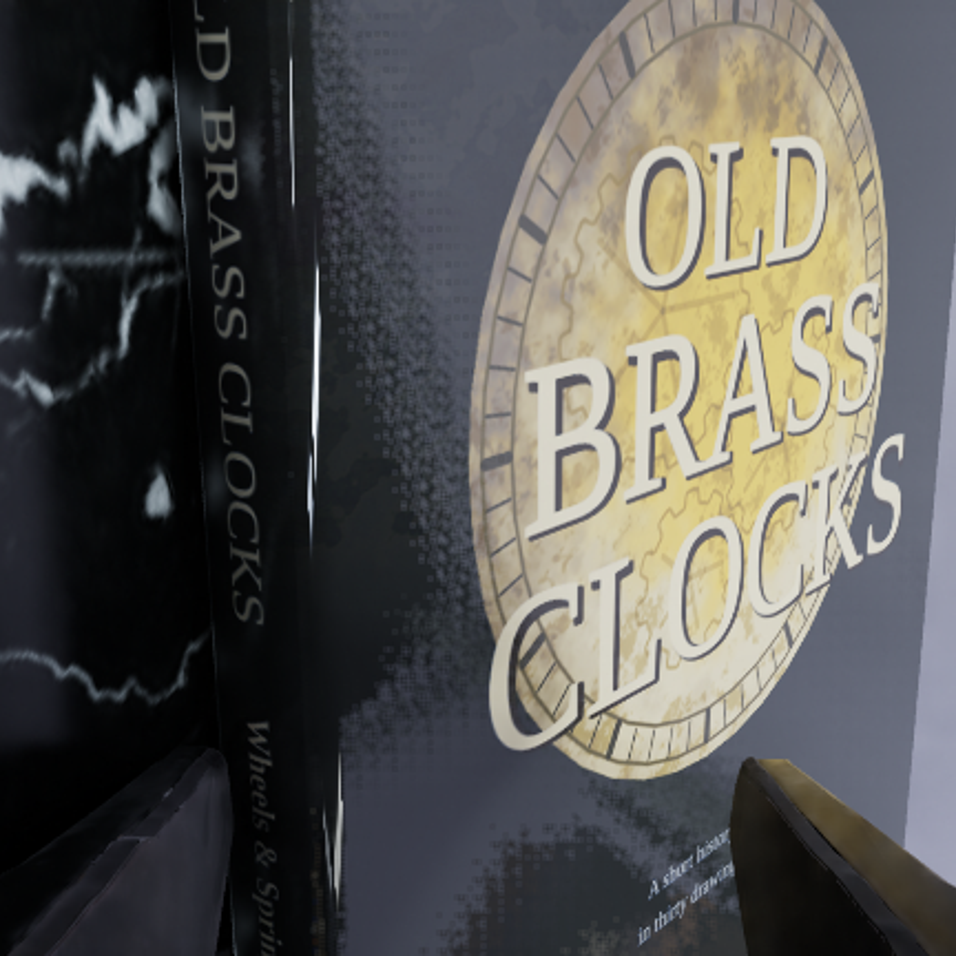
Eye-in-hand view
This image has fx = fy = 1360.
Only counting the approach direction, the spot at pixel 419,687 is forward of the fingertip plane by 0.8 centimetres.
Relative to the jaws, the side-to-side position of the spot at pixel 372,275 is 1.1 centimetres left.
The approach depth from the fingertips to the spot at pixel 372,275 is about 2.6 centimetres.
The forward offset of the spot at pixel 523,244 from the gripper's fingertips along the approach axis is 4.1 centimetres.
